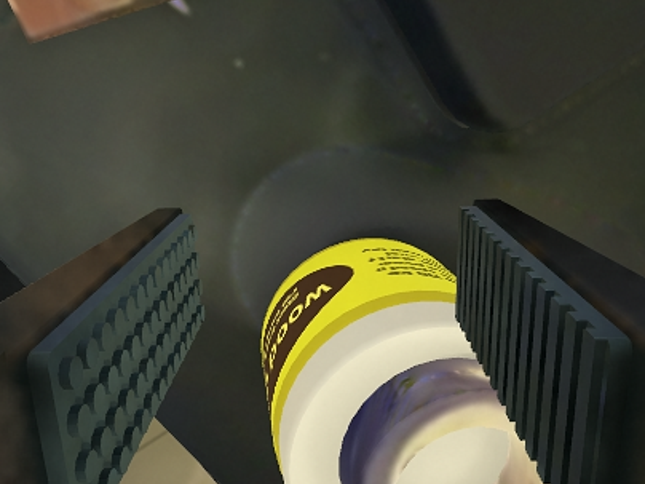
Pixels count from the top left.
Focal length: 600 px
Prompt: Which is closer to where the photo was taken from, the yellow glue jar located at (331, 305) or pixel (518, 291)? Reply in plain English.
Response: Between the yellow glue jar located at (331, 305) and pixel (518, 291), the one closer to the camera is pixel (518, 291).

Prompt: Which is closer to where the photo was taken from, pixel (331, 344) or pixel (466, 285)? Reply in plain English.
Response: Between pixel (331, 344) and pixel (466, 285), the one closer to the camera is pixel (466, 285).

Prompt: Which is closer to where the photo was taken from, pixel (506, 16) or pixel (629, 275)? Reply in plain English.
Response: Between pixel (506, 16) and pixel (629, 275), the one closer to the camera is pixel (629, 275).

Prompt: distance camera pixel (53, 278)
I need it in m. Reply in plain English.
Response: Along the camera's viewing axis, pixel (53, 278) is 0.072 m out.

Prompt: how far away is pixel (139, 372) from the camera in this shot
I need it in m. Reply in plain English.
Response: Pixel (139, 372) sits 0.076 m from the camera.

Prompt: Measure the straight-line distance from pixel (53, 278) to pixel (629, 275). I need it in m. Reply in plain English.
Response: The direct distance between pixel (53, 278) and pixel (629, 275) works out to 0.067 m.

